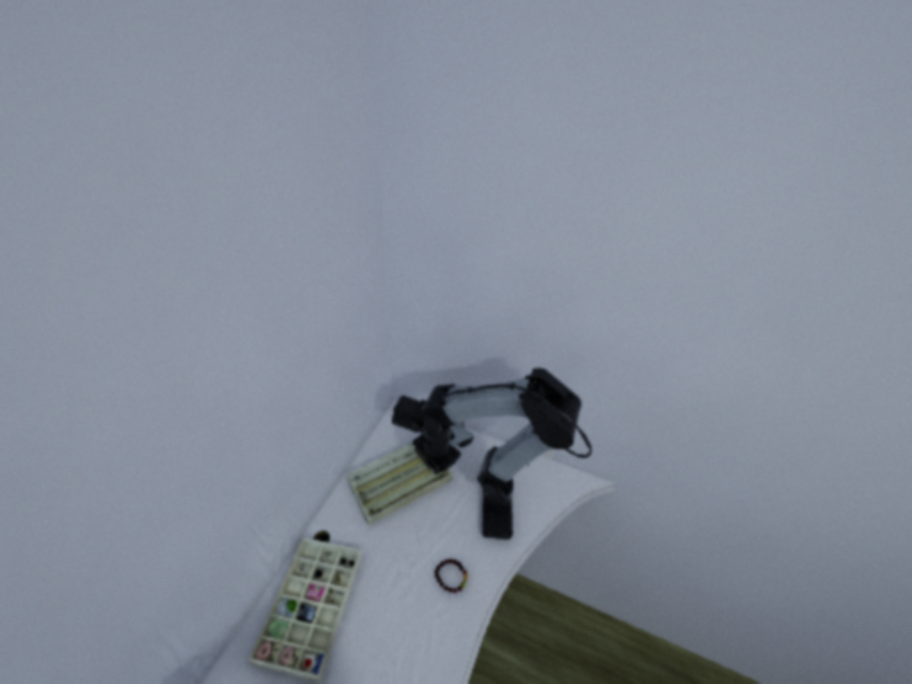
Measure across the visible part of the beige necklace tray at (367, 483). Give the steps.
True span ≈ 14.0 cm
Edge pixels: (387, 454), (411, 502)
Span in pixels = √((411 − 387)² + (502 − 454)²) = 54 px
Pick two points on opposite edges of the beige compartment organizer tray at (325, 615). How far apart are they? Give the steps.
True span ≈ 14.1 cm
Edge pixels: (276, 597), (341, 618)
Span in pixels = √((341 − 276)² + (618 − 597)²) = 68 px
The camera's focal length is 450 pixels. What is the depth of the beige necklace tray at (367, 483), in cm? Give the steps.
Depth = focal length × true span / span in pixels = 450 × 14.0 / 54 = 116.7 cm
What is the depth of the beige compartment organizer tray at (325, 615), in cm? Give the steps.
Depth = focal length × true span / span in pixels = 450 × 14.1 / 68 = 93.3 cm
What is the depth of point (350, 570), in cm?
95.3
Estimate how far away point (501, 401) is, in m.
0.826
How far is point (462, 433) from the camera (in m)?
1.077
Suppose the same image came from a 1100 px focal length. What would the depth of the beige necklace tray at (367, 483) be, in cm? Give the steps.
Depth = focal length × true span / span in pixels = 1100 × 14.0 / 54 = 285.2 cm
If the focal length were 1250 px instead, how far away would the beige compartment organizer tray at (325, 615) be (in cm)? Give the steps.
Depth = focal length × true span / span in pixels = 1250 × 14.1 / 68 = 259.2 cm
